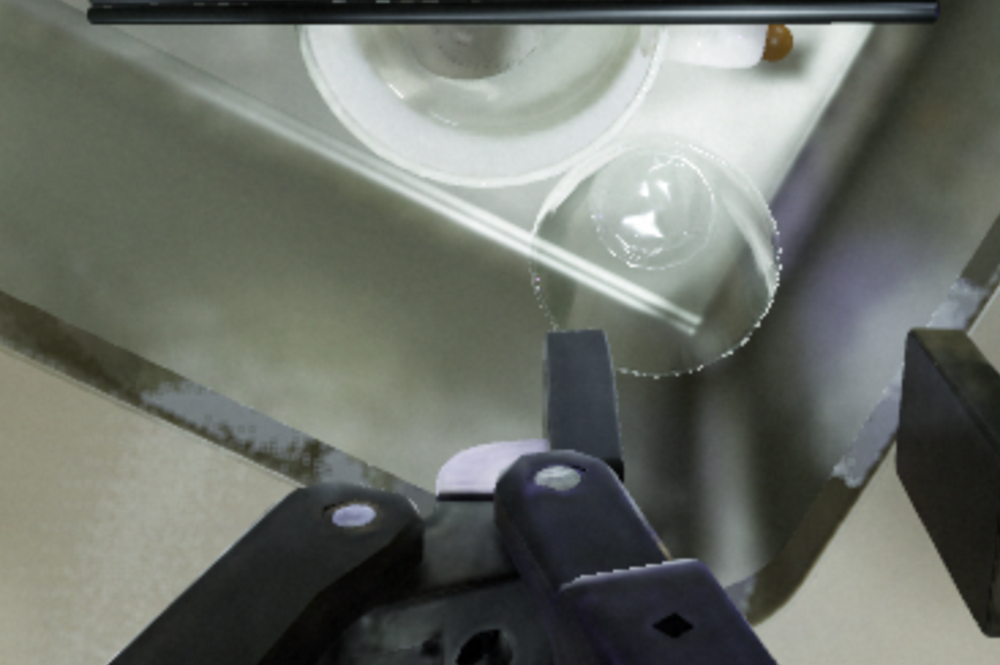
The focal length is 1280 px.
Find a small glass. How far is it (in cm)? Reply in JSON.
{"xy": [652, 287], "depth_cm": 44.2}
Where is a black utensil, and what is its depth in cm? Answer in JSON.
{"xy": [521, 14], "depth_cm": 36.1}
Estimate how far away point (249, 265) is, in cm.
38.1
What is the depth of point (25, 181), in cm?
36.4
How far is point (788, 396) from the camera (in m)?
0.392
